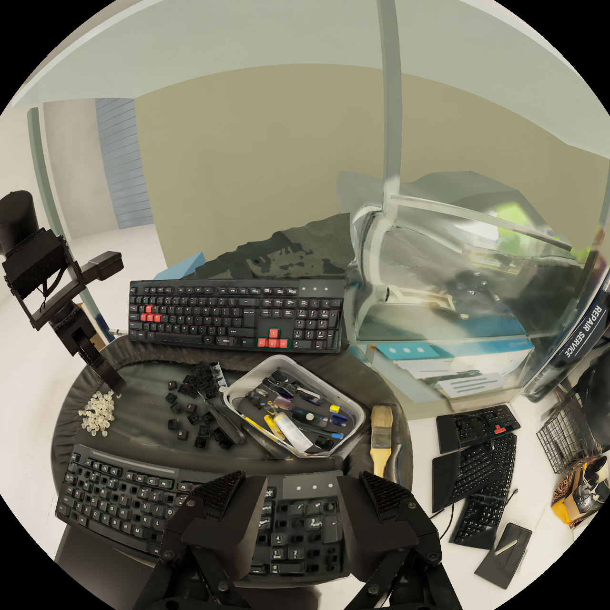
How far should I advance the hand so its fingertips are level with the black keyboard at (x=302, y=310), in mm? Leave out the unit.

256

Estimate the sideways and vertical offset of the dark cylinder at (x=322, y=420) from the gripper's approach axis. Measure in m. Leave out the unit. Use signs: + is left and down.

-0.027, 0.015

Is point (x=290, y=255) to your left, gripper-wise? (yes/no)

yes

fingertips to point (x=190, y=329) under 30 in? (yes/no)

yes

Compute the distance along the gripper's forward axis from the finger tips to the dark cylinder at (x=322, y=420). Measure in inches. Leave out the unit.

6.9

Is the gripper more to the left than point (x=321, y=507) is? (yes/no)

yes

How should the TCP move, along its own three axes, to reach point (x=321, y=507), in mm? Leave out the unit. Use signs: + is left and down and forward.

-22, 98, 81

